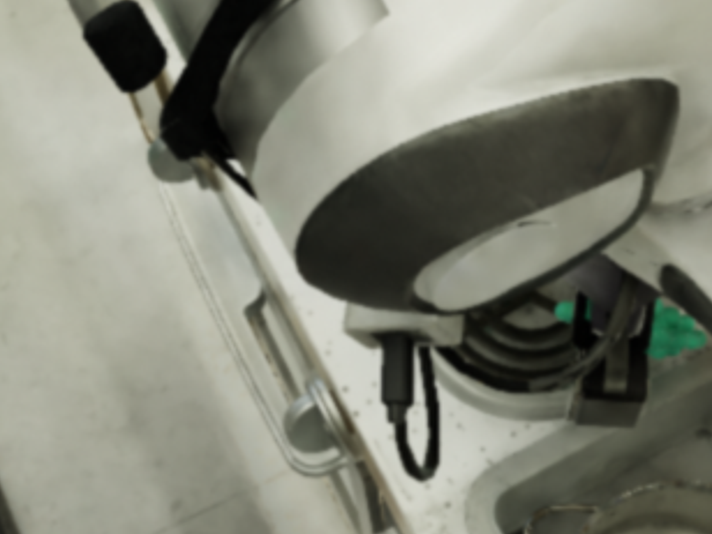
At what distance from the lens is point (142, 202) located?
4.397 feet

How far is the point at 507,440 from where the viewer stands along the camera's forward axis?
619 millimetres

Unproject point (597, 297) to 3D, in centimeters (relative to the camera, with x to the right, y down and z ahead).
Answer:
(9.6, 1.2, 47.3)

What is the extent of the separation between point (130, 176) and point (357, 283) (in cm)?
106.8

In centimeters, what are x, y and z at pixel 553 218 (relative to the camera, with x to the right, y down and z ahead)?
(5.1, -1.3, 31.2)

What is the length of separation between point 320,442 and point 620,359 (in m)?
0.249

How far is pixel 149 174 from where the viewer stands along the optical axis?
1354 millimetres

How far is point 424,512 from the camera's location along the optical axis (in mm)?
605

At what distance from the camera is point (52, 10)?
145.2 centimetres

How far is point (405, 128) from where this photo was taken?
0.291 m

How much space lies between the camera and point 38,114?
1393mm

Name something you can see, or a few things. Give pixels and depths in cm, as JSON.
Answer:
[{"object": "oven knob", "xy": [313, 419], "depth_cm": 67.3}]

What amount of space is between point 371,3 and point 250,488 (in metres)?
0.945

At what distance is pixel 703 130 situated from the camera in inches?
13.42

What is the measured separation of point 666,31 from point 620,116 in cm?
2.3
